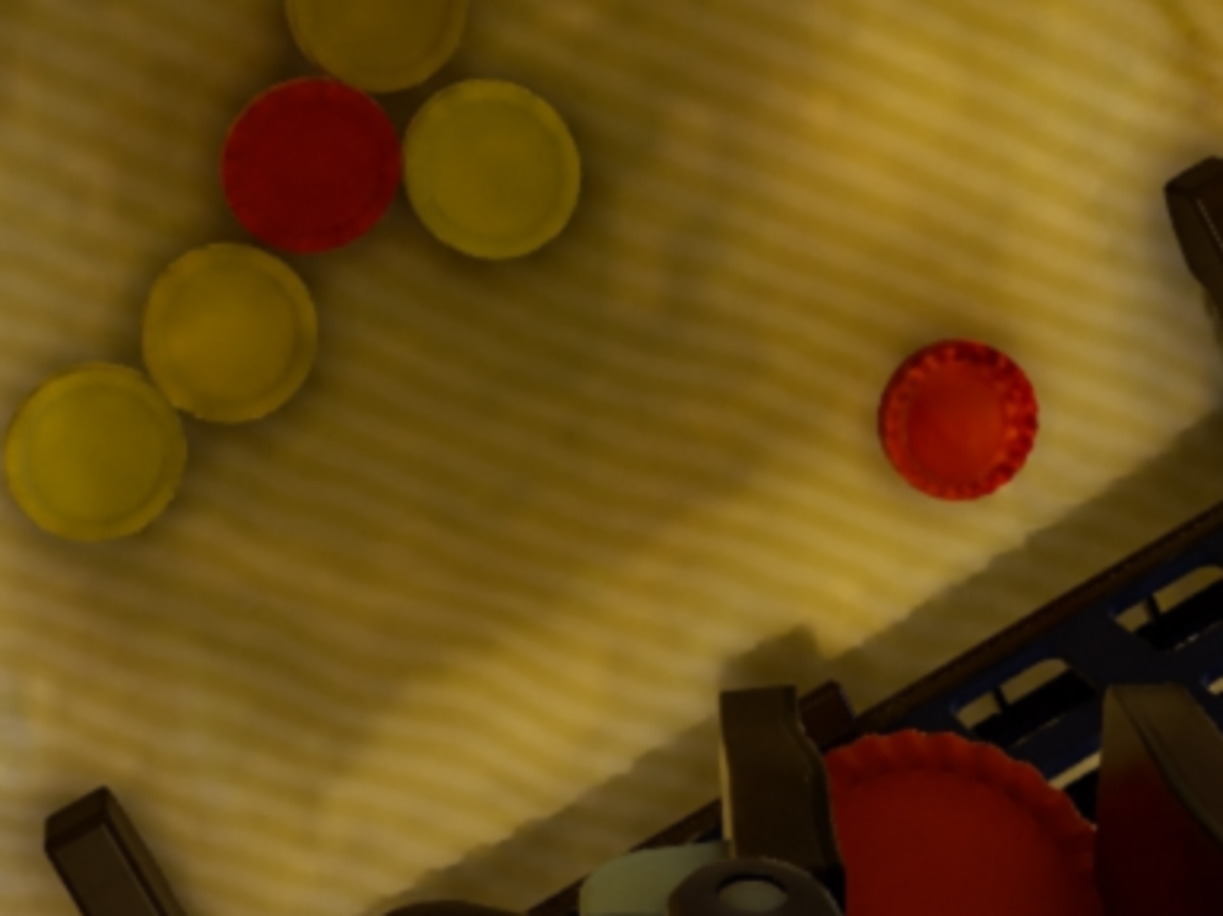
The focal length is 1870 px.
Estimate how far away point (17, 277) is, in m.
0.330
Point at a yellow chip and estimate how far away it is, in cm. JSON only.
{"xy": [356, 23], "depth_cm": 33.3}
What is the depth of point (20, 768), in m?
0.362
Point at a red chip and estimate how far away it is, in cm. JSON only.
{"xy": [936, 423], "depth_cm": 36.9}
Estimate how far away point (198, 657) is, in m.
0.360
